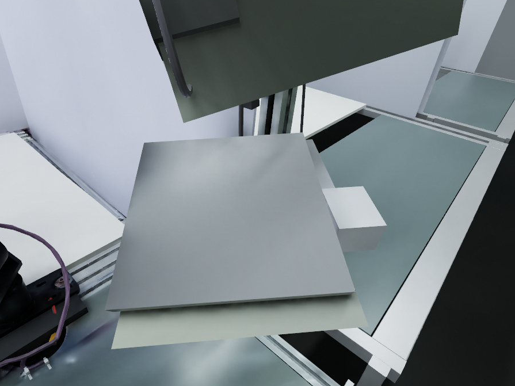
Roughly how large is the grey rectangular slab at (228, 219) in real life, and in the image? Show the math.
Actual span ~ 13.0 cm
Endpoints: (124, 227), (329, 212)
Span in pixels = sqrt((329 - 124)**2 + (227 - 212)**2) = 206 px
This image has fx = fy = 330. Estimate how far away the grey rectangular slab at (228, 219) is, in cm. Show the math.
Distance from the camera = focal length * actual span / span in pixels = 330 * 13.0 / 206 = 20.8 cm
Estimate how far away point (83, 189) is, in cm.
89.4
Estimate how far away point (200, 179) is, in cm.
23.2
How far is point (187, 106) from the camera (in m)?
0.25
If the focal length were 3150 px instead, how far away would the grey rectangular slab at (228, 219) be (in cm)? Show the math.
Distance from the camera = focal length * actual span / span in pixels = 3150 * 13.0 / 206 = 198.8 cm
